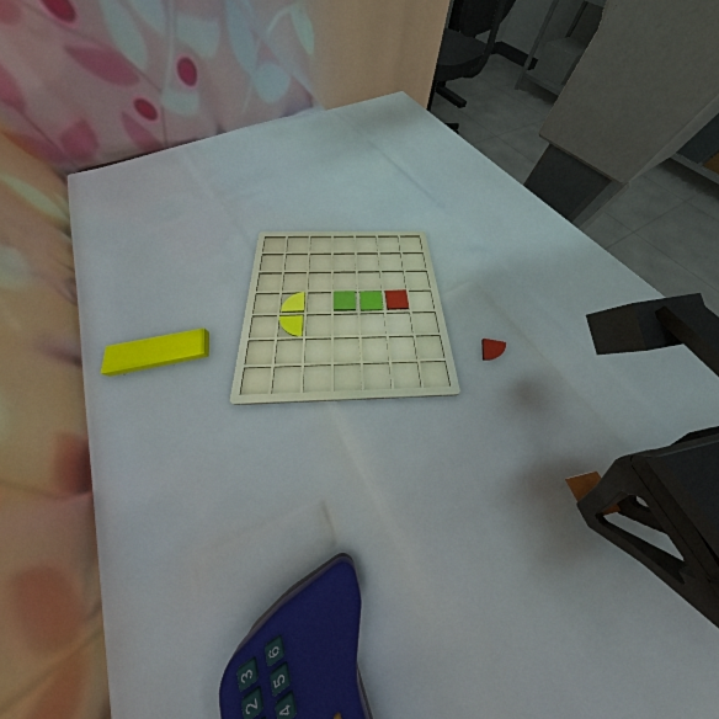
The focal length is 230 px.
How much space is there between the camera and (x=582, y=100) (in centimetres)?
31.1

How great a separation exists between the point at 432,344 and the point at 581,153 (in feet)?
1.386

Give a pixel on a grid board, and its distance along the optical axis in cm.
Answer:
(261, 376), 23.2 cm

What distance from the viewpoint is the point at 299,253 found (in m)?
0.284

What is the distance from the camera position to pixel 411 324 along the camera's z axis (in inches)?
9.99

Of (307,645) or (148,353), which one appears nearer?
(307,645)

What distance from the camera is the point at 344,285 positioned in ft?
0.893

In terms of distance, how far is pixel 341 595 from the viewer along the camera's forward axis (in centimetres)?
15.6

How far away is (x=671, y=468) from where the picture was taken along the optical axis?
9.0cm

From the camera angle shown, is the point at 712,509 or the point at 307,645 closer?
the point at 712,509

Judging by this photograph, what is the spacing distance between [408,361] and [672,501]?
171 mm

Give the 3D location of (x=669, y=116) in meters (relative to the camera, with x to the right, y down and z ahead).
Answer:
(0.385, -0.307, 0.266)

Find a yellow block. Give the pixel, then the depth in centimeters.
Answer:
[140,350], 23.1 centimeters

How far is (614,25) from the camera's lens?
0.258 metres

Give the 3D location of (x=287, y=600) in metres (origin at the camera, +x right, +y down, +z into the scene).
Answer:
(-0.044, 0.146, 0.155)

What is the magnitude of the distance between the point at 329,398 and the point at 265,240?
0.733 feet

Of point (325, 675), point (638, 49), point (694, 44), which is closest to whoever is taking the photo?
point (325, 675)

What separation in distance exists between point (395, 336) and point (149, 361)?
0.244 meters

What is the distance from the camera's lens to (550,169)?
1.295 feet
